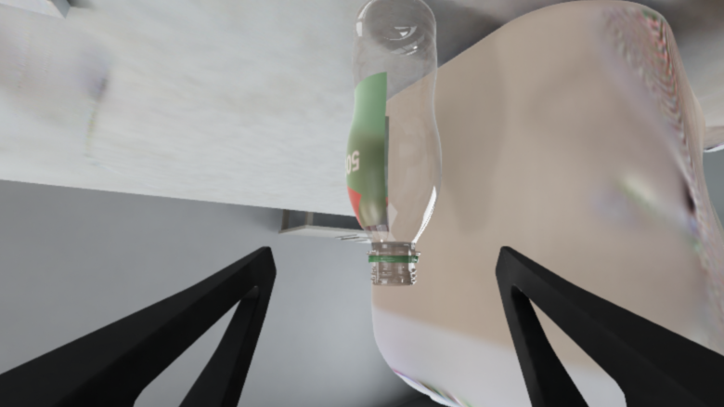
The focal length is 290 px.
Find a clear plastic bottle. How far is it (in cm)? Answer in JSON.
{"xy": [381, 172], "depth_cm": 15.7}
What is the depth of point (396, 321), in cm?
24.7
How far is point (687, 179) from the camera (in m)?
0.15
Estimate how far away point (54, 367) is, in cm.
4.8
